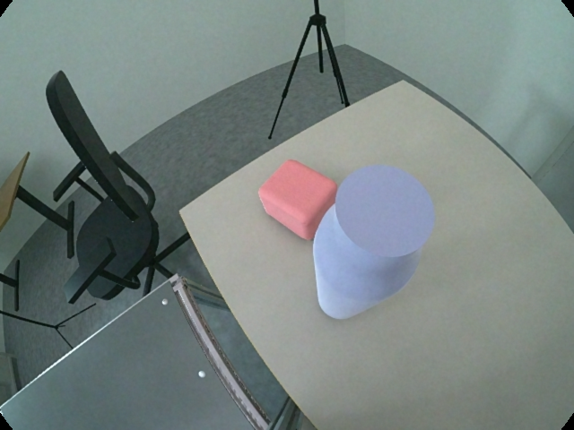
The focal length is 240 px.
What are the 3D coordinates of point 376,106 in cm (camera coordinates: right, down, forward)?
(22.3, -27.2, 53.0)

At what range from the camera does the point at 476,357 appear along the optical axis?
0.25 metres

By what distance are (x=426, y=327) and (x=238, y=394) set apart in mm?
308

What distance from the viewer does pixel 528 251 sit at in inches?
12.06

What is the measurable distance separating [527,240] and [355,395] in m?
0.45

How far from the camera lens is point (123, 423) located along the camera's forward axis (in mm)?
261

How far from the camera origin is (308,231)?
356 mm

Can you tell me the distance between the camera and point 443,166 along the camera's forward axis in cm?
42.4

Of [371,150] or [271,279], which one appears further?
[371,150]

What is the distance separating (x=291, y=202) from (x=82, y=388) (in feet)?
2.03

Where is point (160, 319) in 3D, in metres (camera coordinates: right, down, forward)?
(-0.225, 0.187, 0.360)

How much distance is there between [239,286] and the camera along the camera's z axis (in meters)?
0.37

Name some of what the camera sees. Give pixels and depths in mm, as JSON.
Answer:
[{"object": "lavender flask", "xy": [359, 273], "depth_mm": 118}, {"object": "black tripod stand", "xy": [322, 21], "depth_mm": 860}, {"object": "pink rounded block", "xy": [305, 210], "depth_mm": 331}]

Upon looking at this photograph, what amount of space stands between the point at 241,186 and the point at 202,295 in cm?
23.8

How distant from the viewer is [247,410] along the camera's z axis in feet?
0.94

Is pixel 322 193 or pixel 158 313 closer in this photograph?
pixel 322 193

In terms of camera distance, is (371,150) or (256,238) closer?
(256,238)

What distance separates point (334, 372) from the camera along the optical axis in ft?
0.96
